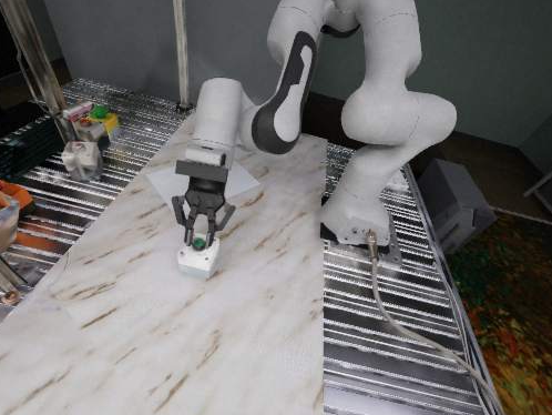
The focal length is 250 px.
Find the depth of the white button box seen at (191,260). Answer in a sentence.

By my estimate, the white button box seen at (191,260) is 540 mm from the camera.

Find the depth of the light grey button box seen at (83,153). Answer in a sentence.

By my estimate, the light grey button box seen at (83,153) is 690 mm from the camera.

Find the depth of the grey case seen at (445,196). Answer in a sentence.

By my estimate, the grey case seen at (445,196) is 897 mm from the camera.

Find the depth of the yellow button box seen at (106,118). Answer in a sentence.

By my estimate, the yellow button box seen at (106,118) is 842 mm from the camera.

